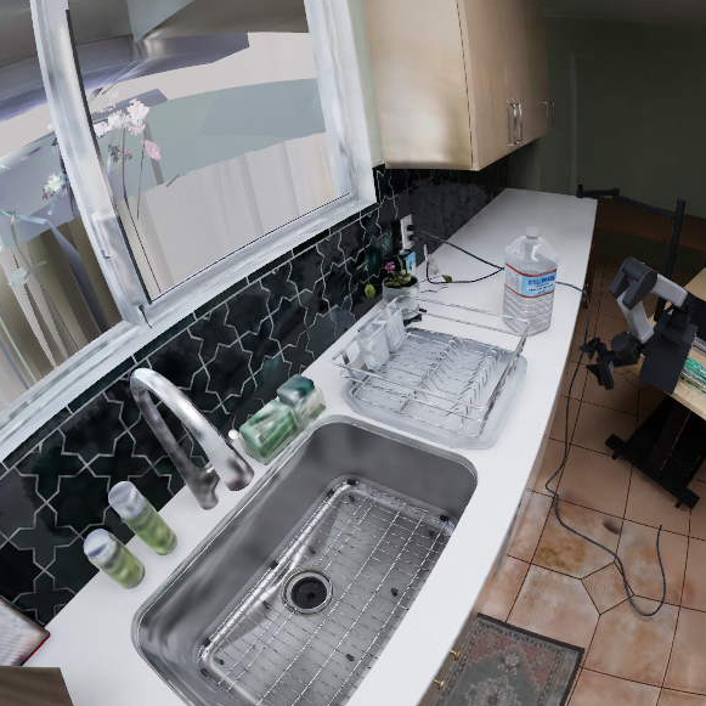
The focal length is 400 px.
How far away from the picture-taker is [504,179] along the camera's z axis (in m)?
2.43

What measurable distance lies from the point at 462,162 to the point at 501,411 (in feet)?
2.37

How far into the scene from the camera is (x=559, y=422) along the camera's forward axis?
198.8cm

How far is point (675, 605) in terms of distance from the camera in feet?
3.38

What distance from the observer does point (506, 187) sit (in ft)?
8.17

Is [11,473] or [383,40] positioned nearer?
[11,473]

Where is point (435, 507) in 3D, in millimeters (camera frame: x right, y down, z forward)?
(202, 378, 925)

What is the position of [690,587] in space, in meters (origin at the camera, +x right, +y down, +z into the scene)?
(1.414, 0.978, 1.061)

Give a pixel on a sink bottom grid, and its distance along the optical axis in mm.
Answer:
(394, 589), 772 mm

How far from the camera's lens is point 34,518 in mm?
520

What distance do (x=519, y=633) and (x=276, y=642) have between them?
0.99 metres

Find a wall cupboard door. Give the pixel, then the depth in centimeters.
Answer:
(479, 71), 92.8 centimeters

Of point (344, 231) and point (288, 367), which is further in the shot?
point (344, 231)

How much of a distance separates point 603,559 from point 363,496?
117.0 cm

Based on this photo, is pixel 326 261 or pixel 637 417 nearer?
pixel 326 261

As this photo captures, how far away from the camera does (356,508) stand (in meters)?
1.00

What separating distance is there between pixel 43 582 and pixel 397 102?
1.50 metres

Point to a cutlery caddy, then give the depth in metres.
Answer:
[391,337], 1.019 metres

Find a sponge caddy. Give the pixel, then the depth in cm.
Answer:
(301, 422), 90.5 cm

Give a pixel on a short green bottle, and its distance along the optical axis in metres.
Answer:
[122,563], 0.584 metres

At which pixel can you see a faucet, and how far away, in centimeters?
[209, 481], 75.1 centimeters

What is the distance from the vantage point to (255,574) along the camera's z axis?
0.84 meters

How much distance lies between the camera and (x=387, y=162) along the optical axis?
1199 millimetres
